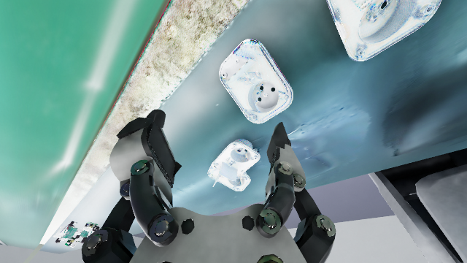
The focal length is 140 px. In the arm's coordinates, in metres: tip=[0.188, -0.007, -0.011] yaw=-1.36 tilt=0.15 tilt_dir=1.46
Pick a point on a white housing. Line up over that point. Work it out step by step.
White housing: at (244, 77)
Going straight down, the gripper lands at: (230, 92)
Offset right in the picture ≈ 0.017 m
Offset up in the picture ≈ 0.025 m
Picture right, in the arm's axes = (cos(yaw), sin(yaw)) = (cos(-1.36), sin(-1.36)) = (0.209, -0.978)
Picture up, in the arm's axes = (-sin(yaw), cos(yaw)) = (0.978, 0.209)
Move = offset right × picture right + offset up × picture up = 0.017 × (0.209, -0.978) + 0.025 × (0.978, 0.209) = (0.028, -0.011) m
Target = tip + move = (0.188, -0.007) + (0.028, -0.011) = (0.216, -0.018) m
Length of the move = √(0.028² + (-0.011)²) = 0.030 m
Lined up before the move (within 0.02 m)? 0.030 ≥ 0.02, so no
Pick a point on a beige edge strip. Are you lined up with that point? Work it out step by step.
Beige edge strip: at (170, 53)
Going straight down, the gripper lands at: (230, 92)
Offset right in the picture ≈ -0.065 m
Offset up in the picture ≈ 0.042 m
Picture right, in the arm's axes = (cos(yaw), sin(yaw)) = (cos(-1.36), sin(-1.36)) = (0.209, -0.978)
Picture up, in the arm's axes = (-sin(yaw), cos(yaw)) = (0.978, 0.209)
Move = offset right × picture right + offset up × picture up = -0.065 × (0.209, -0.978) + 0.042 × (0.978, 0.209) = (0.027, 0.072) m
Target = tip + move = (0.188, -0.007) + (0.027, 0.072) = (0.215, 0.065) m
Length of the move = √(0.027² + 0.072²) = 0.077 m
Lined up (within 0.02 m)? 0.077 ≥ 0.02, so no
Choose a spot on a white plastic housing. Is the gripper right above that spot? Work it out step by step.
White plastic housing: at (235, 161)
Going straight down, the gripper lands at: (230, 92)
Offset right in the picture ≈ 0.014 m
Offset up in the picture ≈ -0.113 m
Picture right, in the arm's axes = (cos(yaw), sin(yaw)) = (cos(-1.36), sin(-1.36)) = (0.209, -0.978)
Picture up, in the arm's axes = (-sin(yaw), cos(yaw)) = (0.978, 0.209)
Move = offset right × picture right + offset up × picture up = 0.014 × (0.209, -0.978) + (-0.113) × (0.978, 0.209) = (-0.108, -0.037) m
Target = tip + move = (0.188, -0.007) + (-0.108, -0.037) = (0.080, -0.044) m
Length of the move = √((-0.108)² + (-0.037)²) = 0.114 m
Lined up (within 0.02 m)? 0.114 ≥ 0.02, so no
